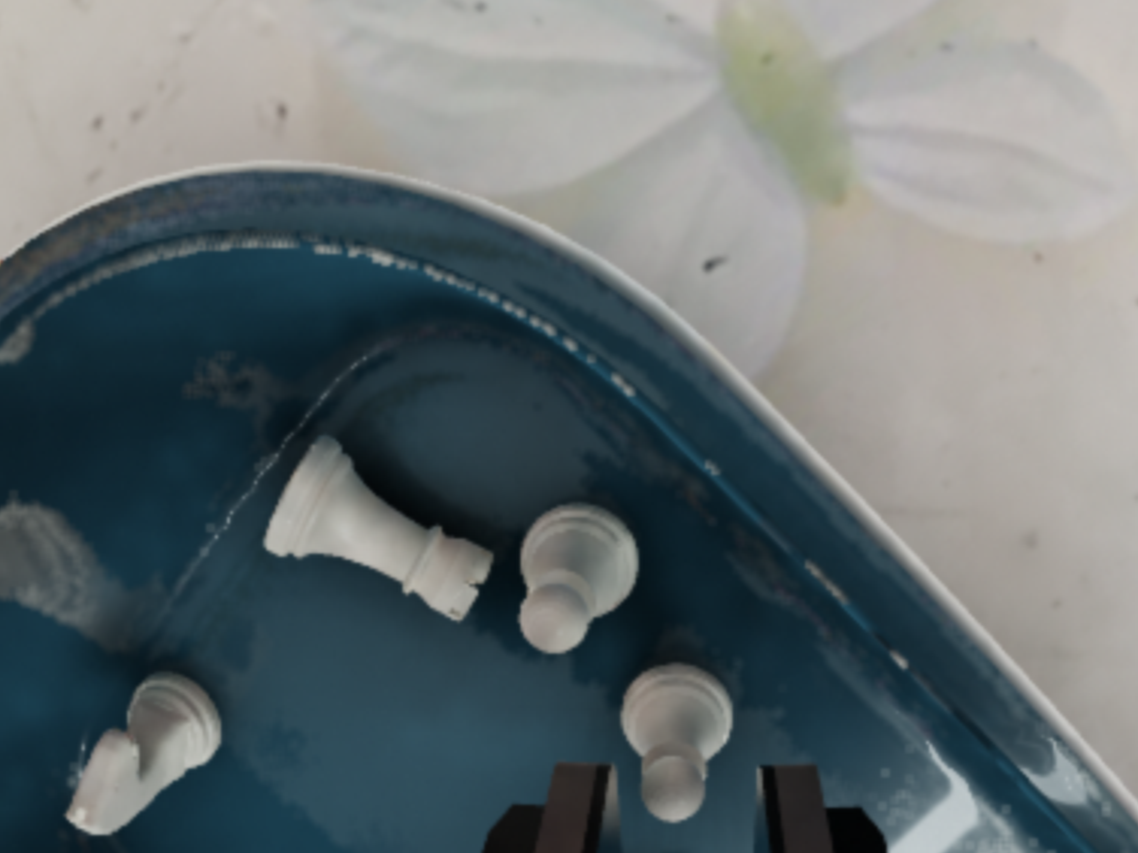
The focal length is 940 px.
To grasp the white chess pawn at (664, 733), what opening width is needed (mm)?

14

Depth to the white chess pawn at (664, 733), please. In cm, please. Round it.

12

